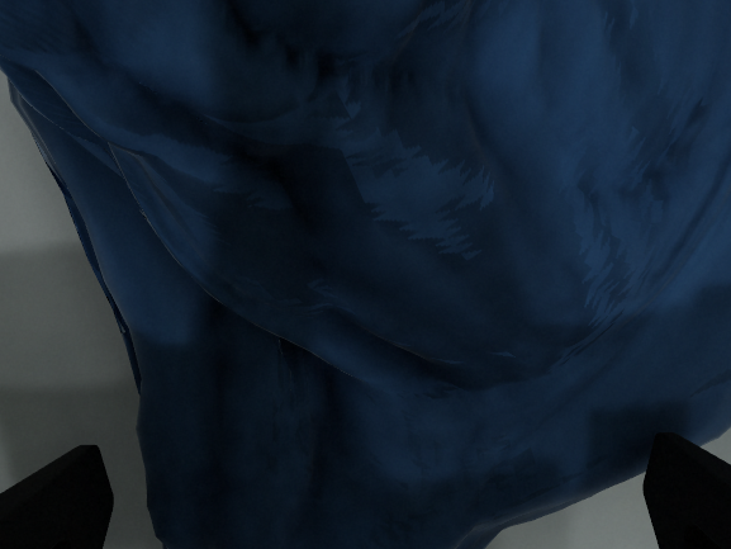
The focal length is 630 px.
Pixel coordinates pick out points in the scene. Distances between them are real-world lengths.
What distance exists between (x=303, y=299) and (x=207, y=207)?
20 mm

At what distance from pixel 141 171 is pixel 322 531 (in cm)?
6.9

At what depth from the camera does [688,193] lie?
9.1 centimetres

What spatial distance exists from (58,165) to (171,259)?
2.1 cm

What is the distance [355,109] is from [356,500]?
0.07 meters

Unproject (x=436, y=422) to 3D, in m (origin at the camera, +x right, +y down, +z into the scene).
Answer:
(0.011, 0.024, 0.100)

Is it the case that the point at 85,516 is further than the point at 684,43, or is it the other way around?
the point at 85,516

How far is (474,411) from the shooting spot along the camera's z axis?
0.10 metres

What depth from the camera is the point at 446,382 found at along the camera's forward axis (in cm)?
10.0

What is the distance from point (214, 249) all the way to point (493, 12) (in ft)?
0.13

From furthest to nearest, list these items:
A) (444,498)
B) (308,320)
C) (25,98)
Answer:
1. (444,498)
2. (308,320)
3. (25,98)

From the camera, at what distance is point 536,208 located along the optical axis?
85 millimetres

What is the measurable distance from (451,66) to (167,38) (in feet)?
0.10

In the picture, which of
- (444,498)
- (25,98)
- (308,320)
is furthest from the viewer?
(444,498)

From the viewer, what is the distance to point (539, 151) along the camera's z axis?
0.08 metres

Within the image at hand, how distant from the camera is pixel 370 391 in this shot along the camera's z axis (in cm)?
9.3

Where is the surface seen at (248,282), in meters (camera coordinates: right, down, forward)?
(-0.013, 0.001, 0.073)

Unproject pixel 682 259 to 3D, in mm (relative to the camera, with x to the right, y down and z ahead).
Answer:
(47, -2, 92)

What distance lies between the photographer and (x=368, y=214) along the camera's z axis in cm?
7.4

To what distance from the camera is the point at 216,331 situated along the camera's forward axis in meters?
0.09

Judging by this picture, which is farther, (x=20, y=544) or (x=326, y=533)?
(x=326, y=533)

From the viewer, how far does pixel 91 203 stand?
8.5 centimetres

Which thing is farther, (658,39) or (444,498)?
(444,498)
